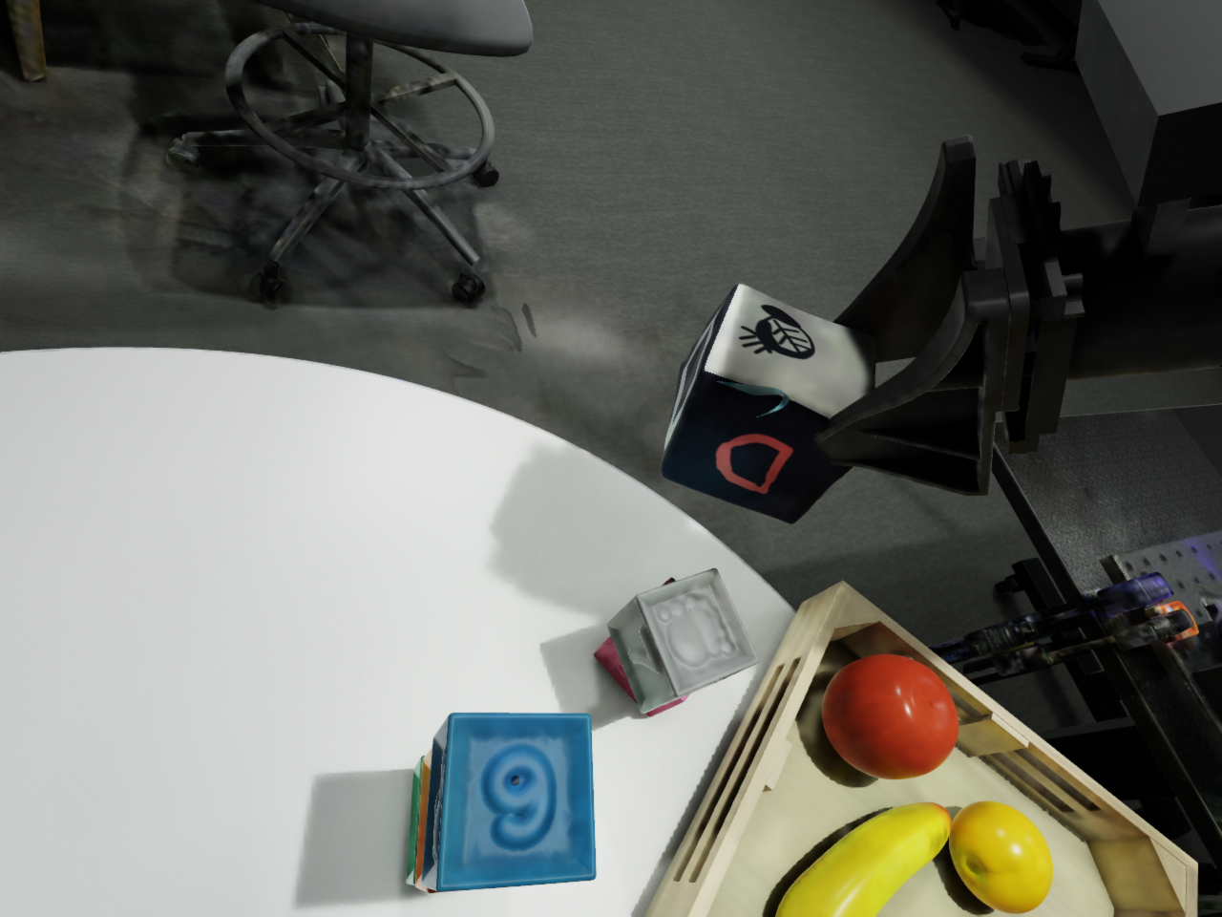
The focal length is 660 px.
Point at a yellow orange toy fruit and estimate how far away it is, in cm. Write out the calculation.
Location: (988, 842)
Opposite edges: (969, 888), (1033, 823)
Apparent size = sqrt((1033 - 969)**2 + (888 - 823)**2) = 91 px
Physical size ~ 5.8 cm
Depth = focal length * physical size / apparent size = 660 * 5.8 / 91 = 42.1 cm
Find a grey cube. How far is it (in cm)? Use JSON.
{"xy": [684, 644], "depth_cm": 34.0}
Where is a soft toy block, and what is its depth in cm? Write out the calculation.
Location: (768, 462)
Opposite edges: (735, 504), (804, 312)
Apparent size = sqrt((804 - 735)**2 + (504 - 312)**2) = 204 px
Physical size ~ 10.1 cm
Depth = focal length * physical size / apparent size = 660 * 10.1 / 204 = 32.7 cm
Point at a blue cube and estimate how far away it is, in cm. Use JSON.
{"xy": [480, 782], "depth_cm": 23.1}
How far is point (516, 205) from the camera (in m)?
1.73
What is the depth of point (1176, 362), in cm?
23.0
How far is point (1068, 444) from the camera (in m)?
0.64
